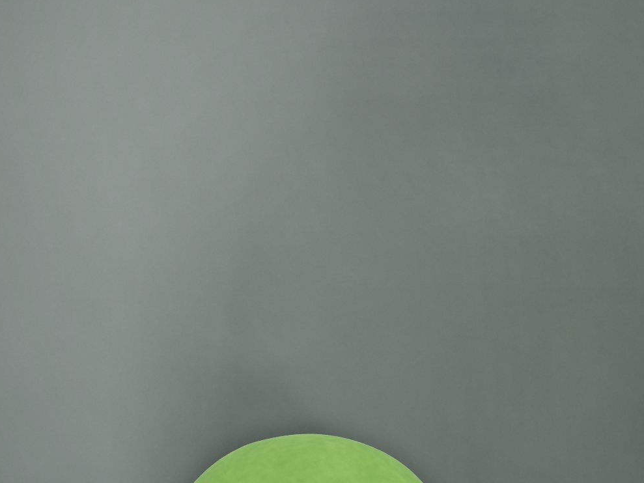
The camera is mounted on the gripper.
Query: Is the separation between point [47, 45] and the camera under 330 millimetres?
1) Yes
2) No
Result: 1
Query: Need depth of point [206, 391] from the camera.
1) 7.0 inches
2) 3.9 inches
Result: 1
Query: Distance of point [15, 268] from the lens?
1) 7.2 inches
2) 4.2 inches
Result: 1
